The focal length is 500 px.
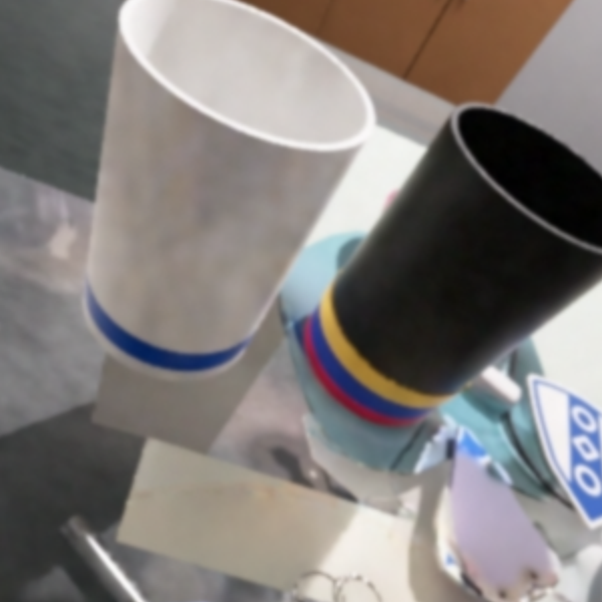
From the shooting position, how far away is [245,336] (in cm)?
26.6

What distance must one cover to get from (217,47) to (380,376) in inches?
7.13

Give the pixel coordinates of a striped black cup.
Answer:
(474,269)

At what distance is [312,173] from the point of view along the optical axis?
0.185 m

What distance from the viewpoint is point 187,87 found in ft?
0.814

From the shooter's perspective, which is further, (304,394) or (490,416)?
(490,416)

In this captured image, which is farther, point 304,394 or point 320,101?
point 304,394

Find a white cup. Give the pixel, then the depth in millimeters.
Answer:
[223,85], 254 millimeters

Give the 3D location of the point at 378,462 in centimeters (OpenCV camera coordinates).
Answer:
(4.5, 9.5, 28.6)

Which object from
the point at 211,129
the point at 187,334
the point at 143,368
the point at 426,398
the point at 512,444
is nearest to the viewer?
the point at 211,129

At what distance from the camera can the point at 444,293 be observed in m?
0.238

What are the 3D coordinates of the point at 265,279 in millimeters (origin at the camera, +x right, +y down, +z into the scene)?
(-16, -9, 226)

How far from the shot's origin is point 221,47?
240 millimetres

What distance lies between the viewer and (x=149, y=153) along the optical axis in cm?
17.9

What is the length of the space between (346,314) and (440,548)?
138 mm

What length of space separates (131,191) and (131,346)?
0.088 meters

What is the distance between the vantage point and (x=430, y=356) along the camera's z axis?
0.853 ft

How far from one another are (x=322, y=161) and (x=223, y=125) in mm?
38

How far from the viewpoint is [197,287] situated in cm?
21.4
